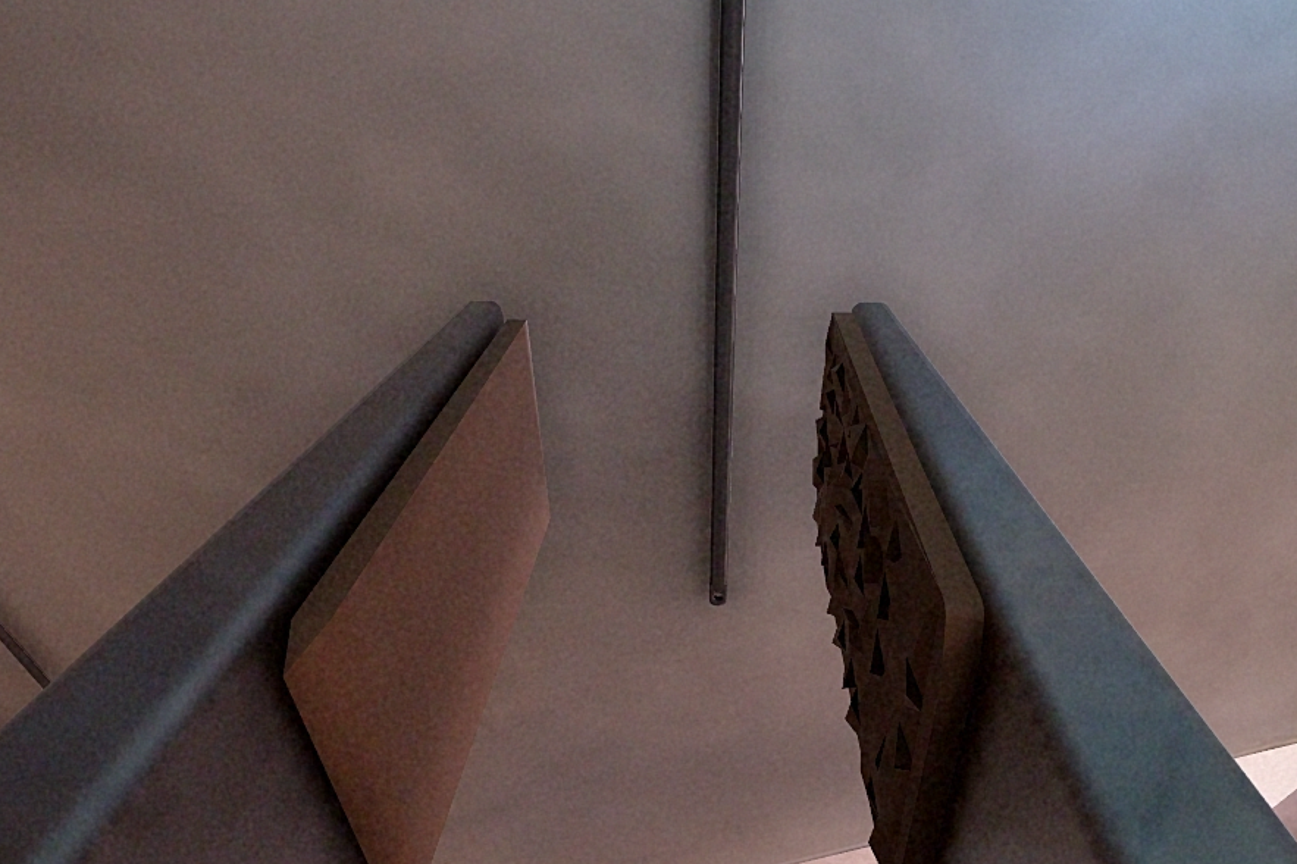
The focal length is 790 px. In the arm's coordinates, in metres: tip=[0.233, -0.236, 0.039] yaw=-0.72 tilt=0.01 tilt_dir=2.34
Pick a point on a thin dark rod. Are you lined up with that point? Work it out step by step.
Thin dark rod: at (720, 429)
Where the gripper would land: (689, 334)
Error right in the picture ≈ 0.004 m
Error up in the picture ≈ -0.012 m
Picture right, in the arm's axes = (cos(yaw), sin(yaw)) = (cos(-0.72), sin(-0.72)) = (0.752, -0.659)
Picture up, in the arm's axes = (-sin(yaw), cos(yaw)) = (0.659, 0.752)
Move = error right × picture right + error up × picture up = 0.004 × (0.752, -0.659) + (-0.012) × (0.659, 0.752) = (-0.005, -0.012) m
New position = tip + move = (0.233, -0.236) + (-0.005, -0.012) = (0.228, -0.248) m
Distance to move = √((-0.005)² + (-0.012)²) = 0.013 m
Lined up (within 0.02 m)? 0.013 < 0.02, so yes
